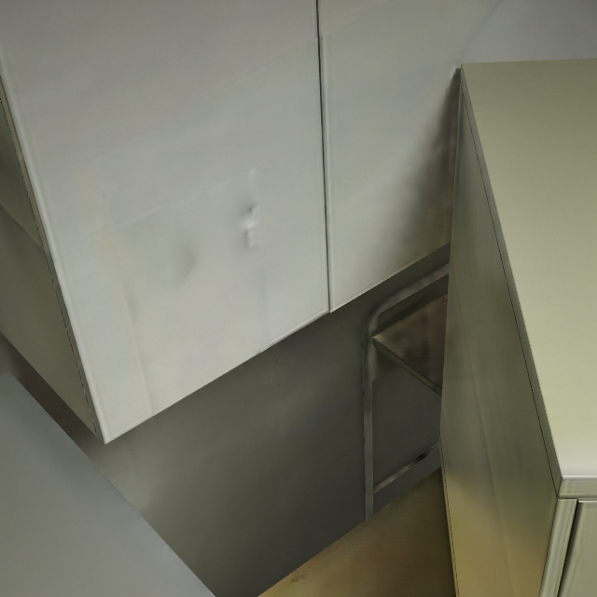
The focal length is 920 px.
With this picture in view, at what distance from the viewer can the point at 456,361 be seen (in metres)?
1.393

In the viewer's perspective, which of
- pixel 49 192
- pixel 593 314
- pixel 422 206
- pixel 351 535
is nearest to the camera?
pixel 593 314

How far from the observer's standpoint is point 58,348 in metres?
1.119

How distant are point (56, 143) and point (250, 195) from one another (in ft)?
0.916

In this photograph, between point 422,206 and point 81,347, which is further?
point 422,206

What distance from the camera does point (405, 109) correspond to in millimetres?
1232

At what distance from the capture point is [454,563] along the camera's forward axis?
149.3 cm

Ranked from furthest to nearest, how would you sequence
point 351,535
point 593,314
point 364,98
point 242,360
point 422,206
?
point 351,535
point 422,206
point 242,360
point 364,98
point 593,314

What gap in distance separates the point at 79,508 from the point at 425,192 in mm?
747

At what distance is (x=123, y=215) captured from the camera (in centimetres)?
100.3

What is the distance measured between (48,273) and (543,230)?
0.532 meters

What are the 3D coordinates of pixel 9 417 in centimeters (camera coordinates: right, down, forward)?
(-28.4, 11.7, 90.0)

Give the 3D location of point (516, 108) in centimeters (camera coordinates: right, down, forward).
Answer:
(27.0, -23.5, 113.7)

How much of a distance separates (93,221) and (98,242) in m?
0.027

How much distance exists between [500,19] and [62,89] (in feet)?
2.190

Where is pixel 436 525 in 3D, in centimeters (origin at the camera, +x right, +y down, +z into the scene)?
(23.9, 39.5, 159.4)

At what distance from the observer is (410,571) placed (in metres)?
1.527

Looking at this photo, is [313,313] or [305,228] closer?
[305,228]

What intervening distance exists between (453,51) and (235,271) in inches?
16.72

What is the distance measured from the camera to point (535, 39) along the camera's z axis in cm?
135.1

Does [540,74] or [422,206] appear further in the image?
[422,206]

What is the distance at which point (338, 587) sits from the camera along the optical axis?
4.960ft

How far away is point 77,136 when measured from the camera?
918 millimetres
